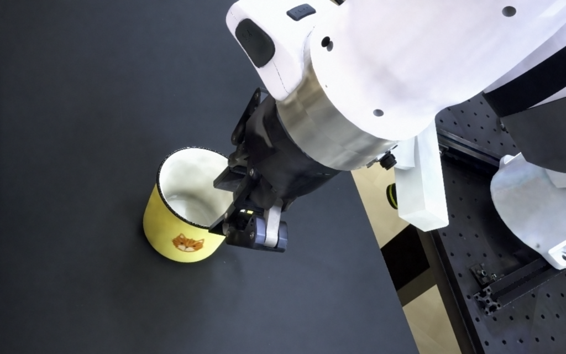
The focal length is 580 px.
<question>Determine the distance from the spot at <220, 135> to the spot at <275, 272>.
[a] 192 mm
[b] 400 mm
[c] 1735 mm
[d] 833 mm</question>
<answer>[a] 192 mm</answer>
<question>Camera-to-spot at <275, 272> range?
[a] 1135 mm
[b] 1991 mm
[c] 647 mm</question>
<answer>[c] 647 mm</answer>
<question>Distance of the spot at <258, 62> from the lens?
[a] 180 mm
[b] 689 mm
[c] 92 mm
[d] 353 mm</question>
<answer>[d] 353 mm</answer>
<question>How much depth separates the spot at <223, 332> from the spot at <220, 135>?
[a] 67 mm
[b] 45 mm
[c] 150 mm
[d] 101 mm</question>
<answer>[c] 150 mm</answer>
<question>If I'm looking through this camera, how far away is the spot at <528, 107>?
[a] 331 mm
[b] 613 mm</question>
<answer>[a] 331 mm</answer>
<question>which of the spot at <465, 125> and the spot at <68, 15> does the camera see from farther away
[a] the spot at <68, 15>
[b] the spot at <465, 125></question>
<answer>[b] the spot at <465, 125></answer>
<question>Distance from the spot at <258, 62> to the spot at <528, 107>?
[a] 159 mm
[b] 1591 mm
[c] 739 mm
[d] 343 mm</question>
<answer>[a] 159 mm</answer>
